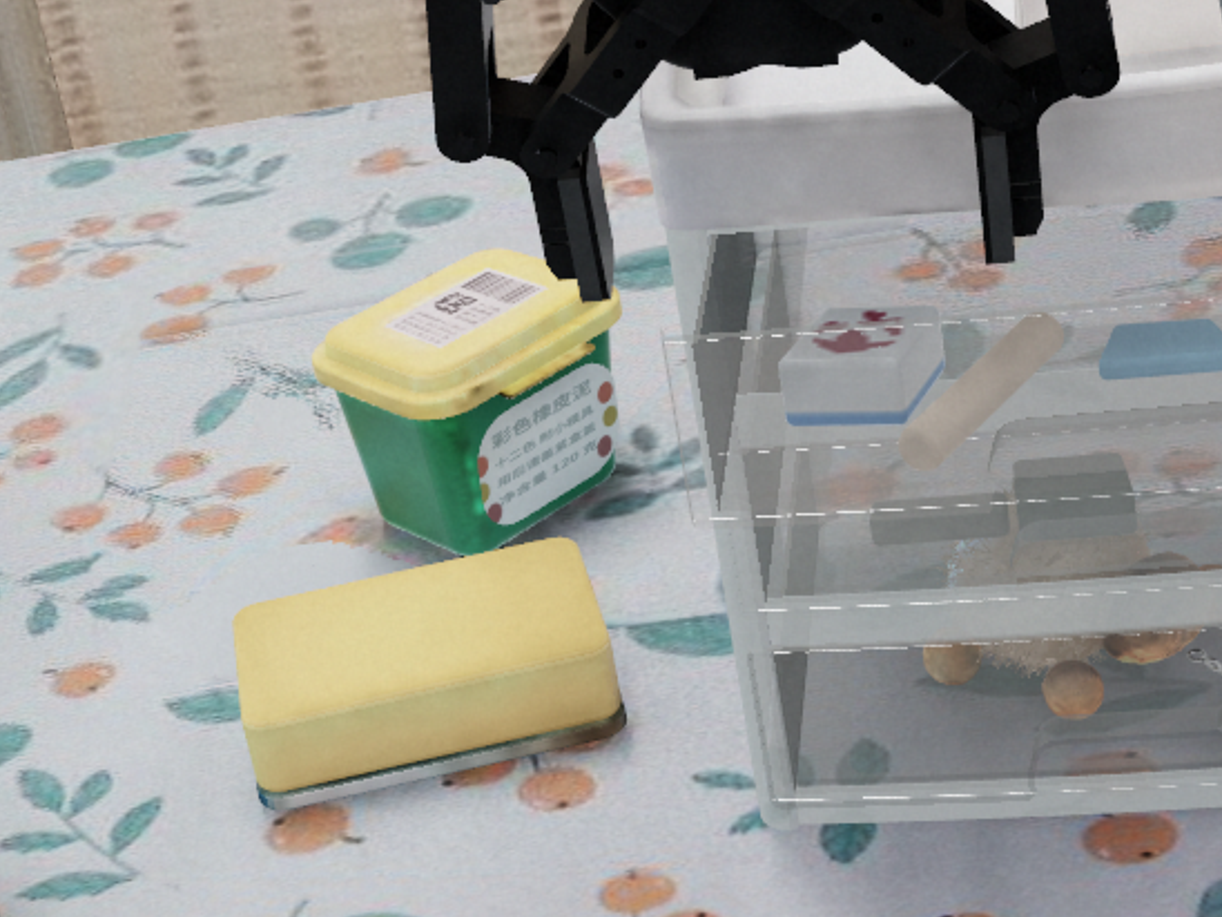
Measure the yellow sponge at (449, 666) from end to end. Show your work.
True size ≈ 11.0 cm
Edge pixels: (241, 713), (606, 631)
Size in pixels = √((606 - 241)² + (713 - 631)²) = 374 px
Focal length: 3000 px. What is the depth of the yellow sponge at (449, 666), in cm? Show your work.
Distance from the camera = focal length · true size / size in pixels = 3000 · 11.0 / 374 = 88.2 cm
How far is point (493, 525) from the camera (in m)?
0.989
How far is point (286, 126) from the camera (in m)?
1.377
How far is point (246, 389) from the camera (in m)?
1.142
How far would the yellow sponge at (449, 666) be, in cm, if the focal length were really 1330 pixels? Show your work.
Distance from the camera = focal length · true size / size in pixels = 1330 · 11.0 / 374 = 39.1 cm
